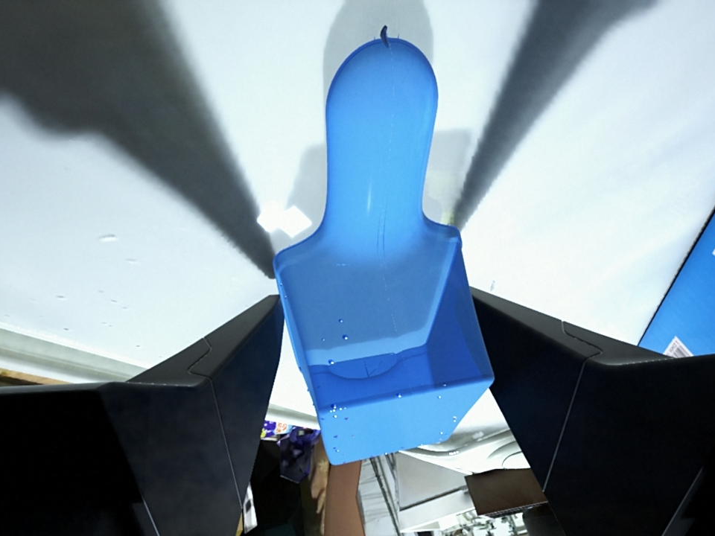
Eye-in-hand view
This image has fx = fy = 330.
Operator: What's the range from the camera to the blue measuring cup near (360, 380)? Measure in cm. A rough figure will do. Answer in a sentence.
Robot: The estimated depth of the blue measuring cup near (360, 380) from the camera is 8 centimetres.
Operator: Range to the spot at (615, 304)? Measure in cm. A rough figure will do. Answer in a sentence.
Robot: From the lens, the spot at (615, 304) is about 19 centimetres away.
Operator: What's the camera depth reading for the spot at (485, 218)? Measure in cm. A rough figure will do. Answer in a sentence.
Robot: The spot at (485, 218) lies at roughly 12 centimetres from the camera.
Operator: Pick the nearer of the spot at (156, 324) and the spot at (150, 200). Answer in a sentence.
Robot: Between the spot at (150, 200) and the spot at (156, 324), the nearer to the camera turns out to be the spot at (150, 200).
Operator: Estimate the distance from the camera to the spot at (12, 191). Measure in cm. A rough figure will do. Answer in a sentence.
Robot: The distance between the lens and the spot at (12, 191) is 7 centimetres.
Operator: So which is further, the spot at (98, 420) or the spot at (182, 72)? Answer in a sentence.
Robot: Between the spot at (98, 420) and the spot at (182, 72), the object deeper in the scene is the spot at (182, 72).
Operator: Tell me the distance between the spot at (156, 324) and the blue measuring cup near (360, 380). Measure in cm. A rough figure will do. Answer in a sentence.
Robot: The vector from the spot at (156, 324) to the blue measuring cup near (360, 380) has a length of 8 centimetres.
Operator: Estimate, in the real 3D scene, the distance from the spot at (485, 218) to the spot at (615, 304). Measure in cm. A rough figure will do. Answer in a sentence.
Robot: As the crow flies, the spot at (485, 218) to the spot at (615, 304) is 13 centimetres.
